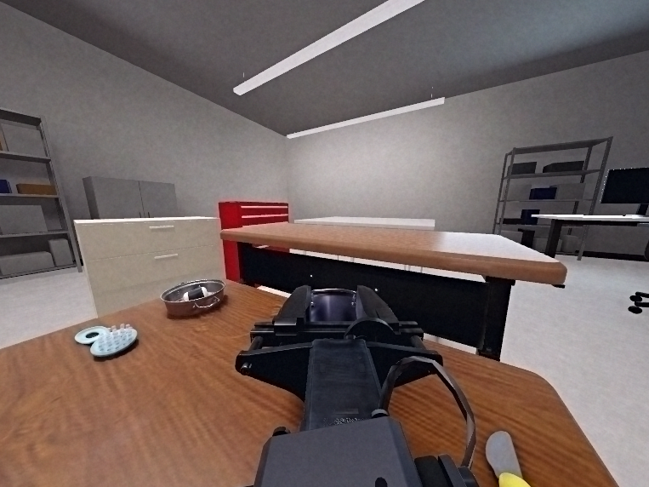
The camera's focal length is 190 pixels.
> Tell me the distance from the viewpoint to the shallow pot located at <180, 308>. Roughly is fine. Reply in plain English.
From where the picture was taken, the shallow pot located at <180, 308> is about 31cm away.
> Would you say the light blue brush located at <121, 343> is behind point <43, 453>, depth-wise, from the camera's view? Yes or no?
yes
> Point <47, 386> — depth? Roughly is fine. Reply in plain English.
The camera's distance to point <47, 386> comes out to 19cm.
> So how far is the toy knife located at <506, 472> from the light blue brush located at <121, 343>? Roughly is fine. Reply in plain English.
The segment joining the toy knife located at <506, 472> and the light blue brush located at <121, 343> has a length of 40cm.
> Depth reading at the toy knife located at <506, 472>? Roughly is fine. Reply in plain English.
The estimated depth of the toy knife located at <506, 472> from the camera is 12cm.
> Looking at this photo, is point <501, 459> farther from the camera than point <537, 379>? Yes or no?
no
> How far does point <202, 358> lie from the point of view of this shot? Roughly is fine. Reply in plain English.
Point <202, 358> sits 23cm from the camera.
